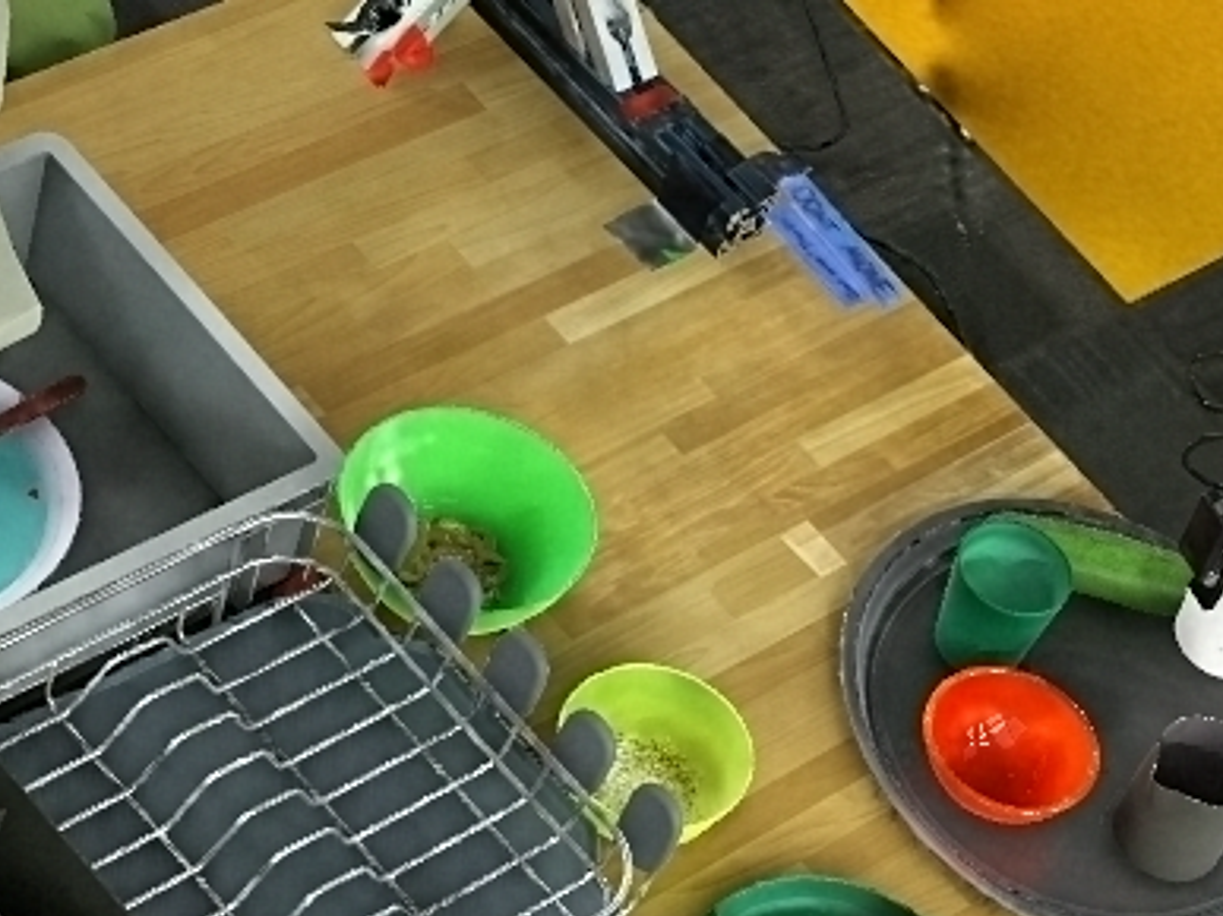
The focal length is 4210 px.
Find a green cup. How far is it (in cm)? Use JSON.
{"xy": [990, 592], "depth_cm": 269.8}
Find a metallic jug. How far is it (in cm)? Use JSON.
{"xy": [1167, 813], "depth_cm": 258.7}
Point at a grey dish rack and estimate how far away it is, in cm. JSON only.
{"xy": [639, 844], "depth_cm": 240.2}
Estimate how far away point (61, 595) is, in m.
2.338
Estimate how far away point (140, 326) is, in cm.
253.4
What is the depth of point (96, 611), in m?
2.359
